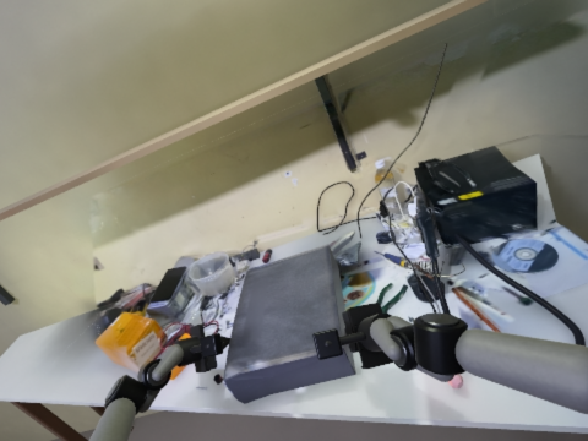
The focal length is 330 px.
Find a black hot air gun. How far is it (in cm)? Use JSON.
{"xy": [431, 245], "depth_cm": 77.0}
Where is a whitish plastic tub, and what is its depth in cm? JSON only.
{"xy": [213, 281], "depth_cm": 107.3}
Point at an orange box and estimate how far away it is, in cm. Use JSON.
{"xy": [130, 349], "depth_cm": 89.5}
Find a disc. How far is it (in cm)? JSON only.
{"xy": [535, 255], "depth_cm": 72.7}
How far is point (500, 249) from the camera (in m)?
0.782
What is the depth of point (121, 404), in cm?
59.1
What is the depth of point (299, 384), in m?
0.679
